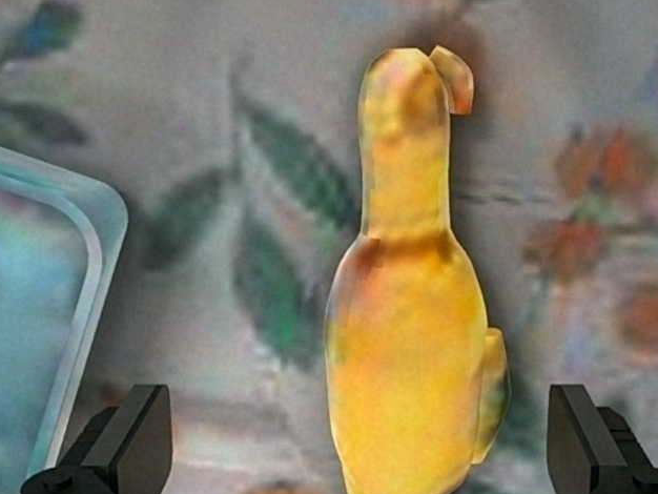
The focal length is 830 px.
Camera-to-yellow rubber chicken @ (425, 355) range? Measure in inches. Reply in plain English.
=> About 7.7 in from the camera.
The spot at (336, 416) — depth? Measure in inches. Reply in plain English.
=> Roughly 8.4 in.
If I'm looking through this camera, how far away is the spot at (455, 481)? Measure in inches. Reply in plain English.
=> Its depth is about 8.4 in.
